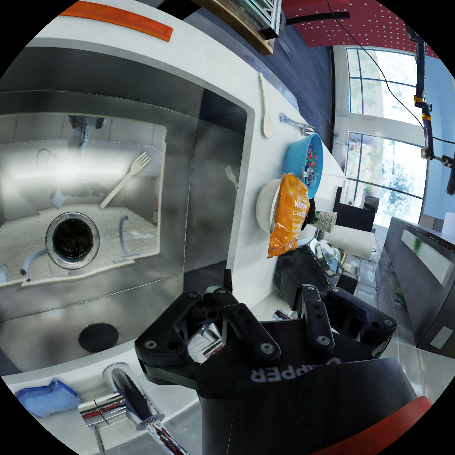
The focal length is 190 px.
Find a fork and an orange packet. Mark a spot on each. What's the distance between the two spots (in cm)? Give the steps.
Fork: pixel (135, 165), depth ≈ 33.2 cm
Orange packet: pixel (285, 227), depth ≈ 33.3 cm
Offset in the image plane ≈ 31.7 cm
Depth offset = 33.3 − 33.2 = 0.1 cm
Distance = √(offset in the image plane² + depth offset²) = √(31.7² + 0.1²) = 31.7 cm
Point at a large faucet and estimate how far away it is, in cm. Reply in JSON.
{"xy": [145, 413], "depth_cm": 14.3}
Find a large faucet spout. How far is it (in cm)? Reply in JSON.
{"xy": [157, 427], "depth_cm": 13.2}
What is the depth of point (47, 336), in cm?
17.9
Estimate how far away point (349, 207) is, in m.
1.127
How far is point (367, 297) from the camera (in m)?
0.630
